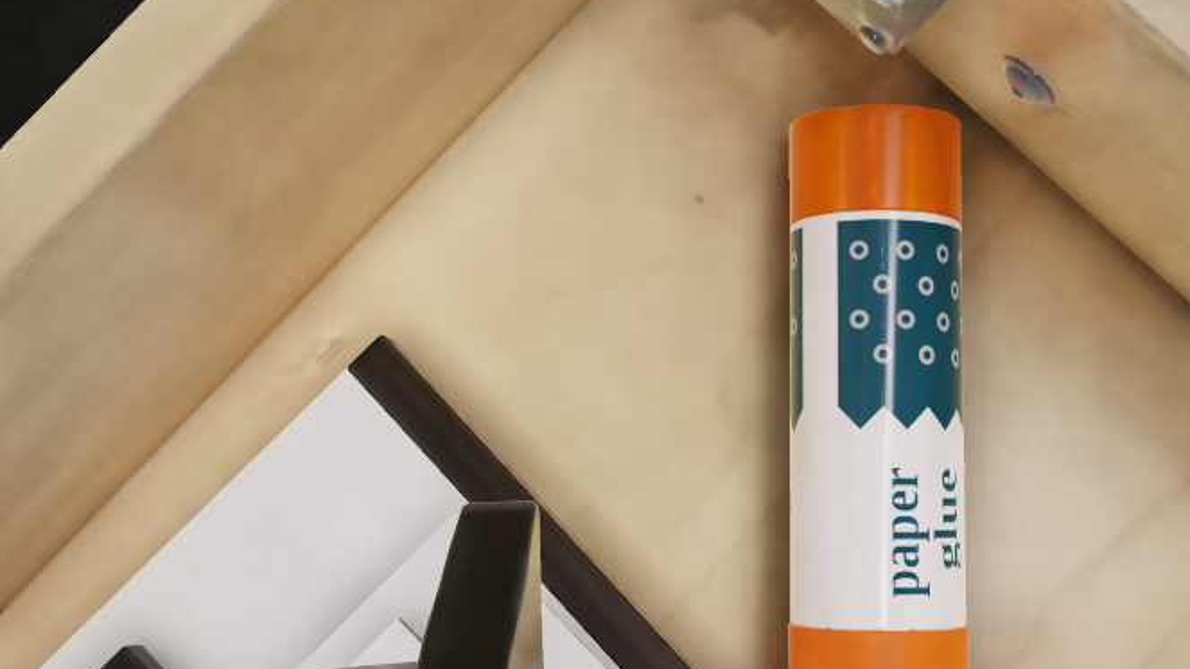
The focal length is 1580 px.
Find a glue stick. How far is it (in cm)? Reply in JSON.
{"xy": [875, 266], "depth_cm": 23.5}
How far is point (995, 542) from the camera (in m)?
0.257
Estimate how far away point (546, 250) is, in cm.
26.8
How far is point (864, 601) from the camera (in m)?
0.230
